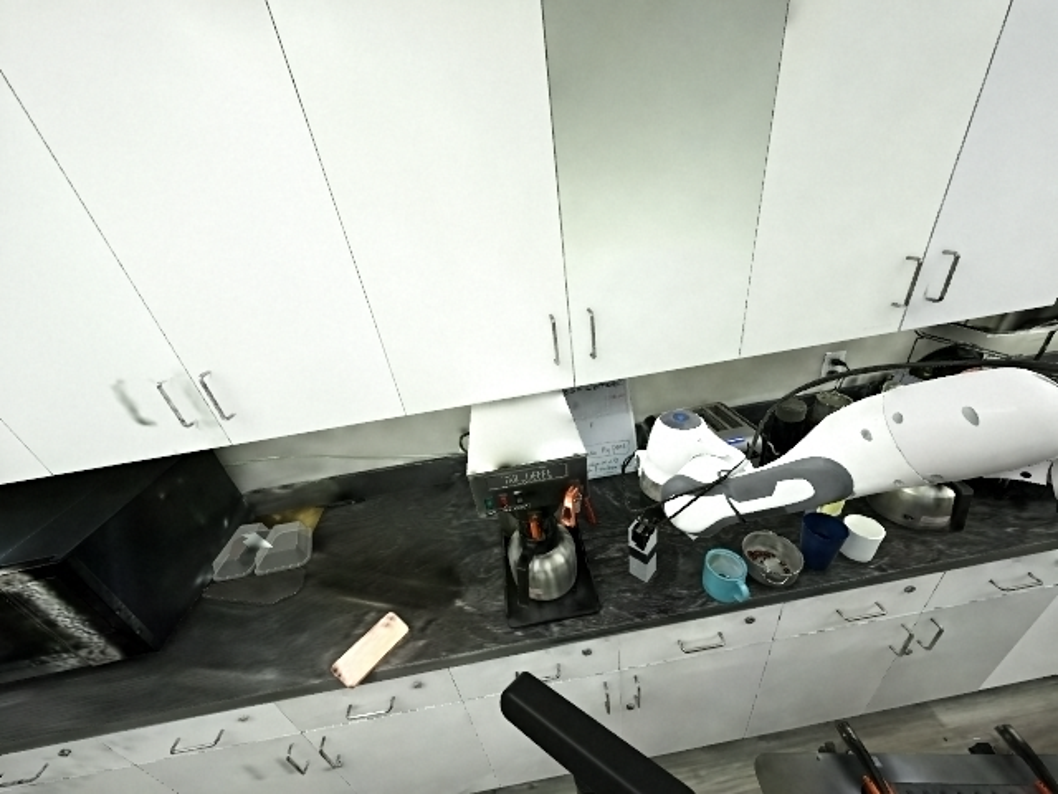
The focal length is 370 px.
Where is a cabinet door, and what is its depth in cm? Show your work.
Position in the image: (663, 692)
Endpoints: (621, 714), (756, 690)
Size in pixels = √((756 − 621)² + (714 − 690)²) = 137 px
Actual size ≈ 39.3 cm
Distance from the camera = focal length × actual size / size in pixels = 370 × 39.3 / 137 = 106.1 cm
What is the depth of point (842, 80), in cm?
64.7
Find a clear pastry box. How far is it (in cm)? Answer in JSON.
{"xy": [260, 550], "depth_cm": 109.1}
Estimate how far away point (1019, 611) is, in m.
1.003
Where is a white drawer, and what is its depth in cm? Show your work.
Position in the image: (759, 631)
Endpoints: (618, 652), (776, 621)
Size in pixels = √((776 − 618)² + (652 − 621)²) = 161 px
Actual size ≈ 39.5 cm
Distance from the camera = focal length × actual size / size in pixels = 370 × 39.5 / 161 = 90.8 cm
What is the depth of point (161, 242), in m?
0.649
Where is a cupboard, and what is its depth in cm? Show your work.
Position in the image: (442, 191)
Endpoints: (337, 207), (556, 188)
Size in pixels = √((556 − 337)² + (207 − 188)²) = 220 px
Actual size ≈ 39.4 cm
Distance from the camera = focal length × actual size / size in pixels = 370 × 39.4 / 220 = 66.3 cm
